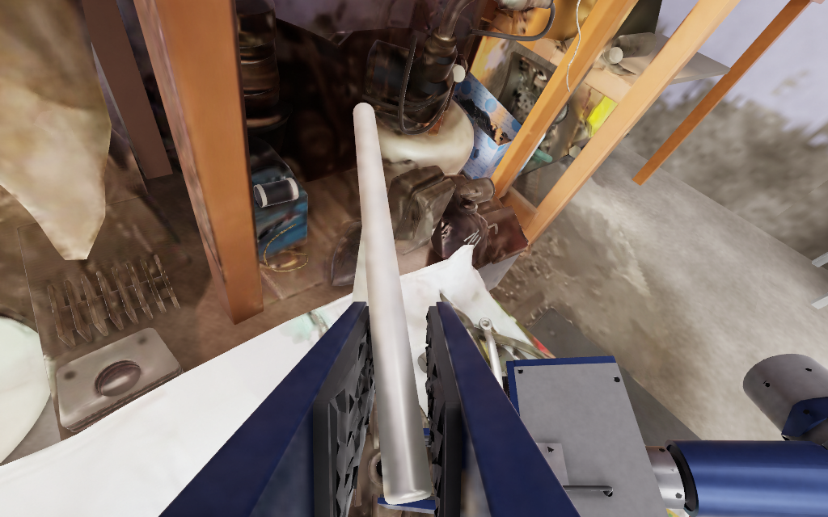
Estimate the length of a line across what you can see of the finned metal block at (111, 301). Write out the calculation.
Actual size ≈ 10.2 cm
Edges: (101, 272), (122, 330)
Size in the image = √((122 − 101)² + (330 − 272)²) = 62 px
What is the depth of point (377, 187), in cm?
9.8
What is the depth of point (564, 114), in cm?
118.1
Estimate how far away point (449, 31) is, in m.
0.607
